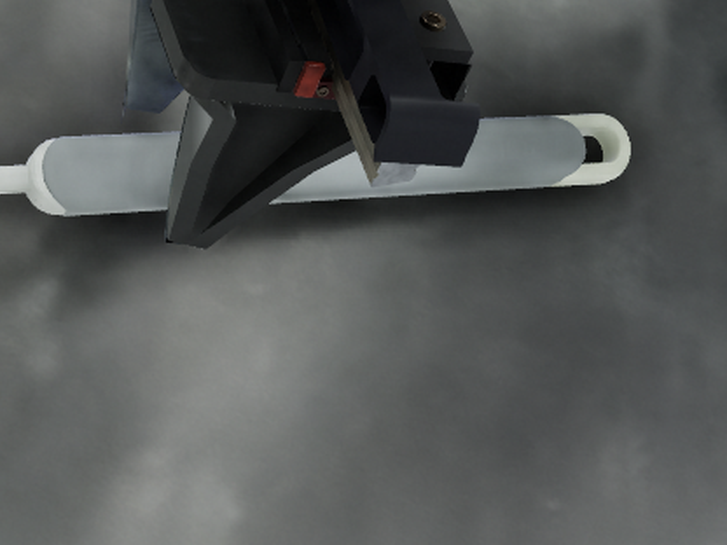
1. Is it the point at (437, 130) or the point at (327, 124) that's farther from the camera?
point at (327, 124)
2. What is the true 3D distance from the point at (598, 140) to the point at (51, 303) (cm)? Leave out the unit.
15.6
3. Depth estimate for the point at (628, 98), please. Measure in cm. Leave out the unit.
48.5
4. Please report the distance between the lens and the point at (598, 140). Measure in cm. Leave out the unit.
47.3
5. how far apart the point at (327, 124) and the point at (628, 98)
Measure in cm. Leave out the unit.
14.2
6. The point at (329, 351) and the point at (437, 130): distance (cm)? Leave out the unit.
14.3
